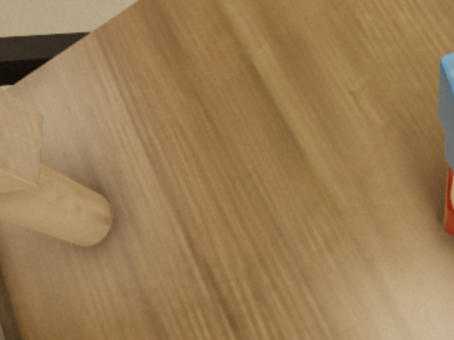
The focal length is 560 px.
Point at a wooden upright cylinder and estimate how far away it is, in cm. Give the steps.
Position in the image: (64, 210)
Edges: (27, 227), (47, 167)
Apparent size = √((47 - 27)² + (227 - 167)²) = 63 px
Physical size ≈ 2.9 cm
Distance = focal length · physical size / apparent size = 560 · 2.9 / 63 = 25.8 cm
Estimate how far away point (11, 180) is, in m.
0.19
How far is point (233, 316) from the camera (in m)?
0.26
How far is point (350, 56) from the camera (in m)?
0.27
